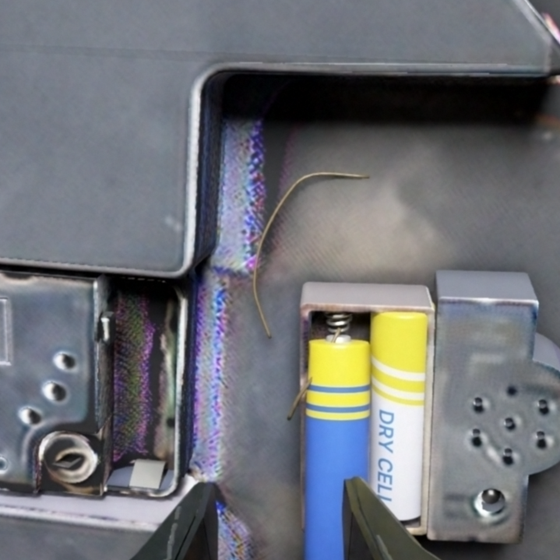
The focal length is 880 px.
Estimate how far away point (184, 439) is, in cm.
20.4
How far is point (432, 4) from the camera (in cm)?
15.8
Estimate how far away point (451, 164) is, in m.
0.187
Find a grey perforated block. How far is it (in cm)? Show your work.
Location: (489, 397)
Opposite edges: (429, 538), (442, 270)
Size in the image = √((442 - 429)² + (538 - 270)²) = 268 px
Actual size ≈ 6.0 cm
Depth = focal length × actual size / size in the image = 880 × 6.0 / 268 = 19.7 cm
